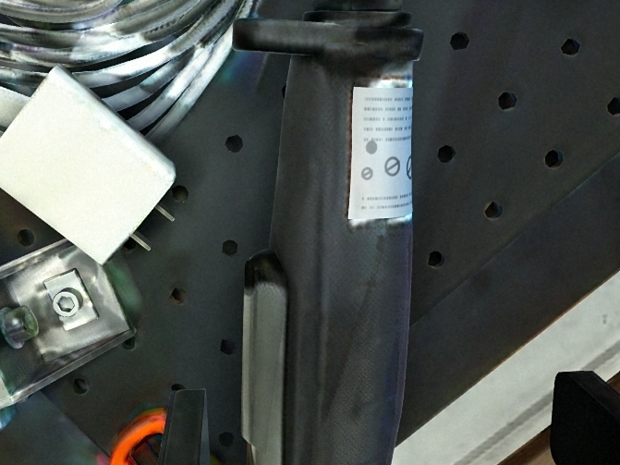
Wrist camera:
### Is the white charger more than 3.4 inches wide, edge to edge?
No

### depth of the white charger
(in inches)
8.5 inches

